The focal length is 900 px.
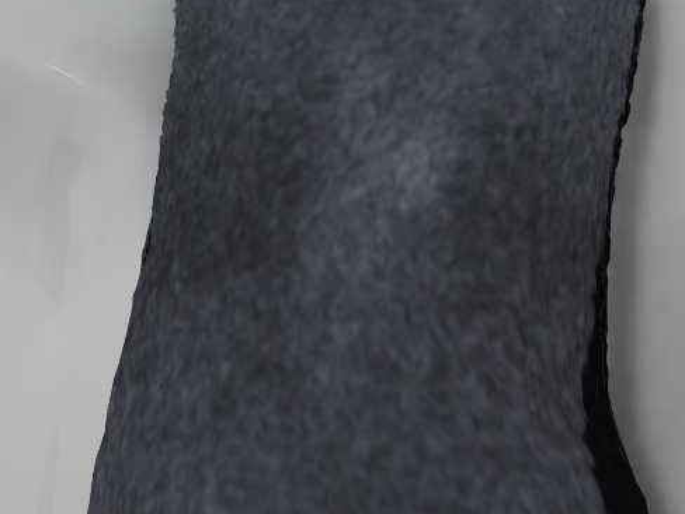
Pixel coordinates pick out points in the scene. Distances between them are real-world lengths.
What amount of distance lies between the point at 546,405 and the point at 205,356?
5.5 centimetres

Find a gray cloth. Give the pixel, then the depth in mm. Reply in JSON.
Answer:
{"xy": [458, 367], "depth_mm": 135}

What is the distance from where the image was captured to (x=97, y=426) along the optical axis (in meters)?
0.229

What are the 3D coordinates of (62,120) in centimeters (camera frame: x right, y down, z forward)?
(-6.7, -3.3, 22.3)

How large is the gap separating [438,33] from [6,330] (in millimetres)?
173

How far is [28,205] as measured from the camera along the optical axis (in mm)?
252

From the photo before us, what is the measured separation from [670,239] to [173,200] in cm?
9.6

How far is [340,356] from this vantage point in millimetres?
139

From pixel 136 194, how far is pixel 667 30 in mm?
124

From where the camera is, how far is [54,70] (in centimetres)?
21.8

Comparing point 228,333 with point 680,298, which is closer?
point 228,333

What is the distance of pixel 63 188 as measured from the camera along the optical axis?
23.8cm

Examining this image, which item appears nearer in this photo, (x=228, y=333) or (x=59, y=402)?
(x=228, y=333)

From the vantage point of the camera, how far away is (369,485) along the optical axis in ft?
0.431

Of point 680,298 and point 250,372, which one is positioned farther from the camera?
point 680,298

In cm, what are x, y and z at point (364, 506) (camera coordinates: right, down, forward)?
(0.3, 3.6, 13.0)

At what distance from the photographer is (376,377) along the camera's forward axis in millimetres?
136

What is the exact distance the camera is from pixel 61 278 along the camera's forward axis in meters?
0.256
